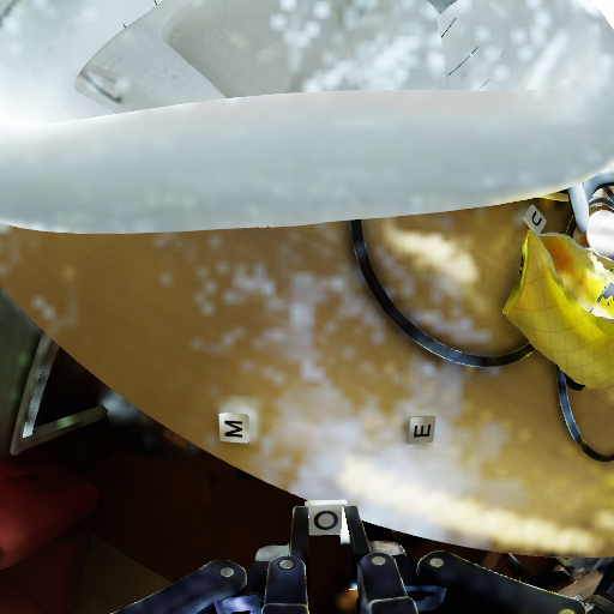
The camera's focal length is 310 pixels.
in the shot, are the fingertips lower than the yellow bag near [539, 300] Yes.
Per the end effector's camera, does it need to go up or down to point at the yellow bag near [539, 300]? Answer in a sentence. In the camera picture, the jaws need to travel toward the yellow bag near [539, 300] by going up.
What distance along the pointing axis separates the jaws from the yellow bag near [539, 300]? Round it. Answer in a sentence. Along the gripper's pointing direction, the yellow bag near [539, 300] lies ahead of the fingertips by 3 centimeters.
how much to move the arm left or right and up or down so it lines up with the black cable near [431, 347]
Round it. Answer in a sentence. You point straight at the black cable near [431, 347] after moving 7 centimeters right and 8 centimeters up.
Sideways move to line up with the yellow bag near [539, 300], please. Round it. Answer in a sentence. The lateral move that lines the hand up with the yellow bag near [539, 300] is 14 centimeters right.
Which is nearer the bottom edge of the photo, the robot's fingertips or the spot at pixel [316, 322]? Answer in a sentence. The robot's fingertips are closer to the bottom edge than the spot at pixel [316, 322].
